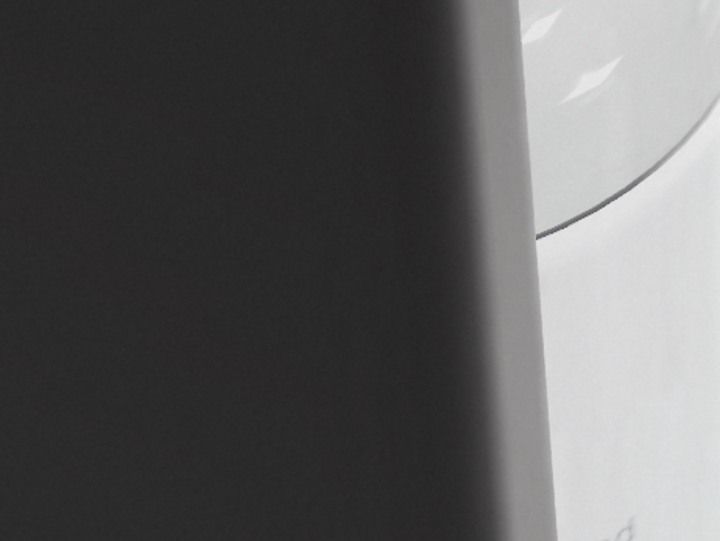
**I'd like the distance from the camera to the surface at x=423, y=192. (Unit: centimeters) Roughly is fine. Spell it out.**
thirty-two centimetres

**What is the distance between the surface at x=284, y=498 and the surface at x=683, y=153, measured point to point (centimeters)? Roughly is fine. Spell it out.**
twelve centimetres

**Estimate the real-world distance between the surface at x=192, y=364 and the surface at x=44, y=99. (Unit: centimeters) Roughly is fine. Spell it out.**
two centimetres

**In this picture, how far from the camera is the surface at x=44, y=99 (centimeters)? Roughly is fine. Spell it out.**
thirty-two centimetres

**How far is it from the surface at x=67, y=388 over to the surface at x=423, y=192 (centimeters)? Roughly is fine. Spell it out.**
three centimetres

**Estimate the camera's range to the surface at x=192, y=364. (Unit: centimeters) Roughly is fine. Spell it out.**
thirty-three centimetres

**Between the surface at x=284, y=498 and the surface at x=683, y=153, how much farther out is the latter (centimeters)? Roughly is fine. Spell it out.**
eleven centimetres

**Depth of the surface at x=127, y=396 from the viewer (centimeters)? Roughly is fine. Spell it out.**
thirty-four centimetres

